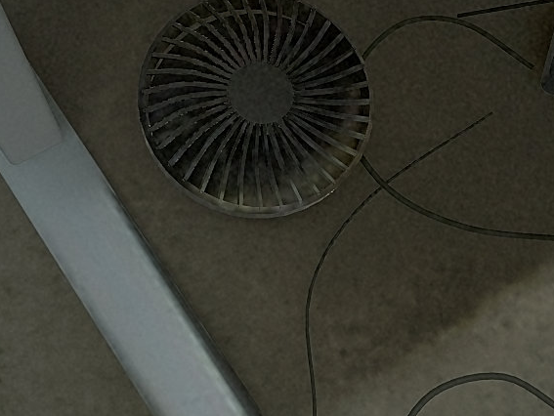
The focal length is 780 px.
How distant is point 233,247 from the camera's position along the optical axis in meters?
0.718

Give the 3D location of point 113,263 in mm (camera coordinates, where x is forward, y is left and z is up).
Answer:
(674, 137, -46)

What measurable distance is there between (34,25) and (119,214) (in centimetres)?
22.6

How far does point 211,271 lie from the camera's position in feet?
2.328

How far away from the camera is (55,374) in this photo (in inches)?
26.56

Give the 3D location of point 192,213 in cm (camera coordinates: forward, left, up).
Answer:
(72.5, 7.7, -0.4)

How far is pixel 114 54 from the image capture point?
76.9cm

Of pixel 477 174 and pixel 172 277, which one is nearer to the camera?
pixel 172 277

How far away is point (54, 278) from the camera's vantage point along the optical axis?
699 millimetres

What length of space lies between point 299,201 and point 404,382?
18.6 centimetres

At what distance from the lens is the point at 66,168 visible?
2.286 feet

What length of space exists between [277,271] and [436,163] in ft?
0.628

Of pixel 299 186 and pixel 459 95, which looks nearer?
pixel 299 186

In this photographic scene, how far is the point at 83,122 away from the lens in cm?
74.5

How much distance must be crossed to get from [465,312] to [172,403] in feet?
0.896

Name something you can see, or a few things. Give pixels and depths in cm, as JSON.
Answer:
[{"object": "floor fan", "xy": [279, 88], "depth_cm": 67.3}]

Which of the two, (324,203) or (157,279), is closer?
(157,279)

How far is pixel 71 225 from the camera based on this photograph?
68.2cm
